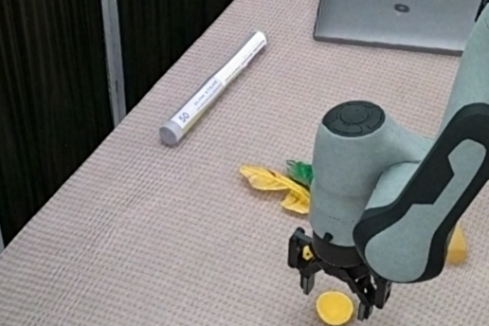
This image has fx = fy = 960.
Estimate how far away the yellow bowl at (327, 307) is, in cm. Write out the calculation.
Real size ≈ 4.9 cm
Edge pixels: (317, 308), (353, 308)
Size in pixels = 353 - 317 = 36 px
Distance from the camera = focal length × real size / size in pixels = 960 × 4.9 / 36 = 130.7 cm
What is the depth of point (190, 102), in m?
1.643
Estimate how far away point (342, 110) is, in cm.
111.0
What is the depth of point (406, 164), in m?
1.076
